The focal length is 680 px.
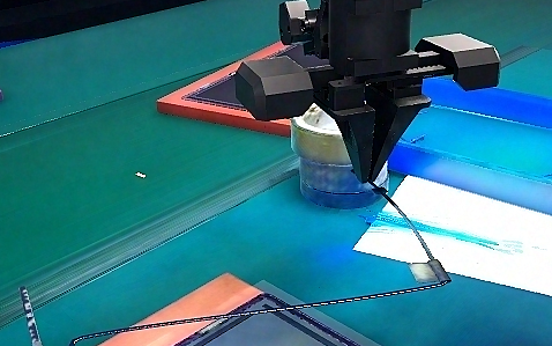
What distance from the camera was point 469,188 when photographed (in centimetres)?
76.2

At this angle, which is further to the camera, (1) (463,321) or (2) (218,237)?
(2) (218,237)

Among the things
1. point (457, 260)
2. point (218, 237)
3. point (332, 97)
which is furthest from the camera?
point (218, 237)

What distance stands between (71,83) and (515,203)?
78.7 centimetres

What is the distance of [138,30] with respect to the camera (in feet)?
5.020

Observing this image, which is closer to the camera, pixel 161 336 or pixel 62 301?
pixel 161 336

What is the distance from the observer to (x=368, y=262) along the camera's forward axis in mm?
650

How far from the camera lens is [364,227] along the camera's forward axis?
27.94 inches

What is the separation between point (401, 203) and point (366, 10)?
0.344 metres

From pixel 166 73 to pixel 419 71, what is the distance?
0.797 m

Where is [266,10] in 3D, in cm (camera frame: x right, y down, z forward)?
(-2.4, -39.2, 166.5)

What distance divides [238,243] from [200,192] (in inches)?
5.20

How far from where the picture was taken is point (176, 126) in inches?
39.15

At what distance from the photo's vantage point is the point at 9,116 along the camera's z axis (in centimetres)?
105.0

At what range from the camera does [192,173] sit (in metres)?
0.849

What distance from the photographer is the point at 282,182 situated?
811 millimetres

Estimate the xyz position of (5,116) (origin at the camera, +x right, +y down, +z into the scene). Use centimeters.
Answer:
(-42.0, -8.8, 105.0)
